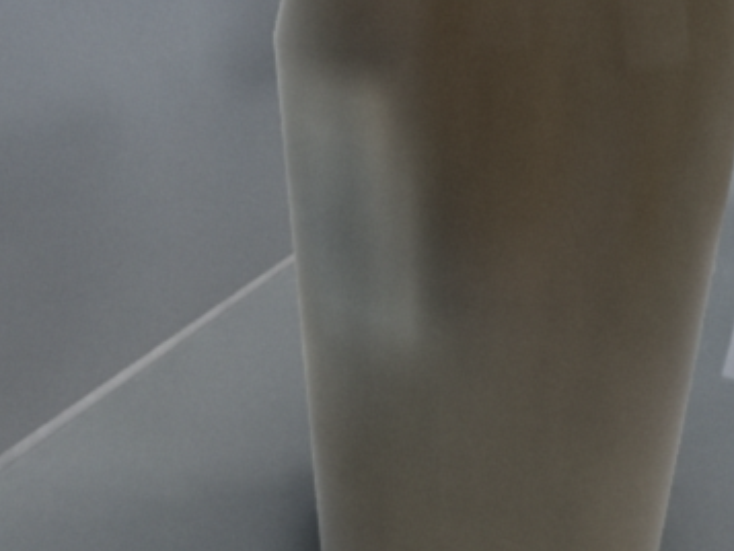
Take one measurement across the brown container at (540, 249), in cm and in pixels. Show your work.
Real size ≈ 5.0 cm
Endpoints: (292, 242), (715, 255)
Size in pixels = √((715 - 292)² + (255 - 242)²) = 423 px
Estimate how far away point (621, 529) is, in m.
0.104
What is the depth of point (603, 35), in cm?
7.0
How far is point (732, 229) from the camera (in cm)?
27.1
